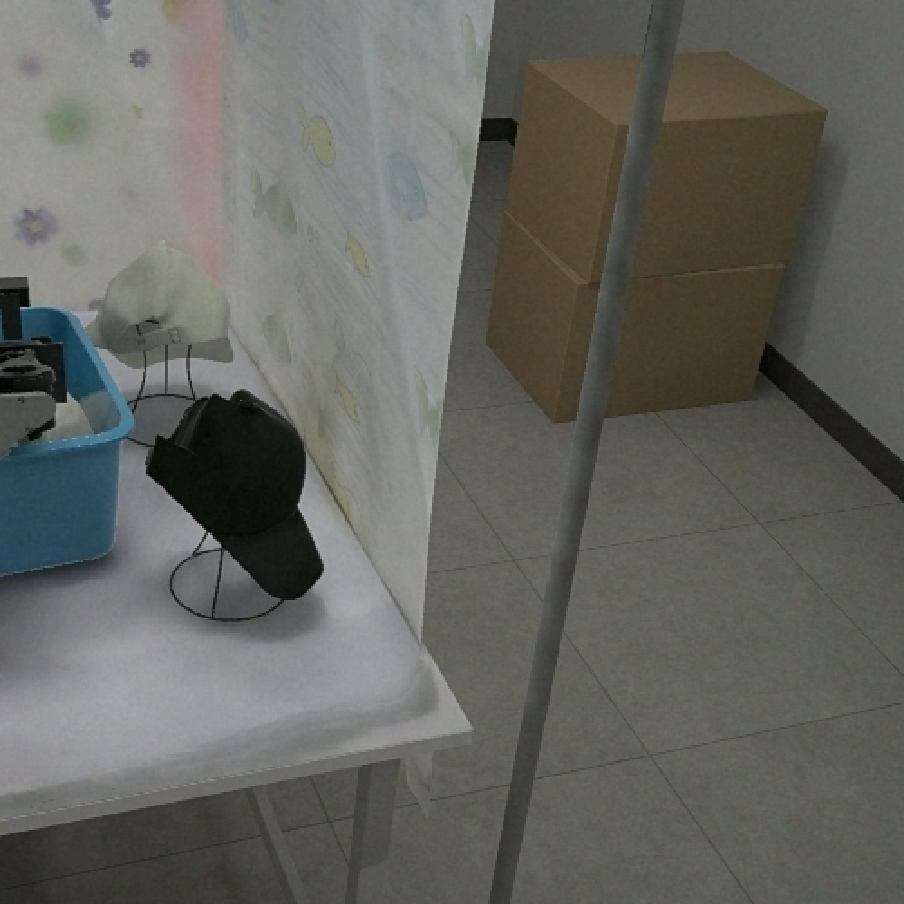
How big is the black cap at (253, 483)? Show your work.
True size ≈ 20.7 cm
Endpoints: (183, 414), (316, 545)
Apparent size = sqrt((316 - 183)^2 + (545 - 414)^2) = 187 px
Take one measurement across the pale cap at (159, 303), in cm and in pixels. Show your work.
True size ≈ 16.0 cm
Endpoints: (99, 307), (227, 299)
Apparent size = sqrt((227 - 99)^2 + (307 - 299)^2) = 128 px
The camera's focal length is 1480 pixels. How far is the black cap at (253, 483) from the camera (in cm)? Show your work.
Distance = focal length * true size / apparent size = 1480 * 20.7 / 187 = 163.8 cm
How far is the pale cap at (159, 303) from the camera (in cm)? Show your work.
Distance = focal length * true size / apparent size = 1480 * 16.0 / 128 = 185.0 cm
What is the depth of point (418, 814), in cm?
246.3
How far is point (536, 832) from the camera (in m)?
2.454
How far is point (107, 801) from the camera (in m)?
1.427
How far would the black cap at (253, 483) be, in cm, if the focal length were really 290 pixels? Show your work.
Distance = focal length * true size / apparent size = 290 * 20.7 / 187 = 32.1 cm
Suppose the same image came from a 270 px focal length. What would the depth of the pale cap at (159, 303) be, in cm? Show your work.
Distance = focal length * true size / apparent size = 270 * 16.0 / 128 = 33.8 cm
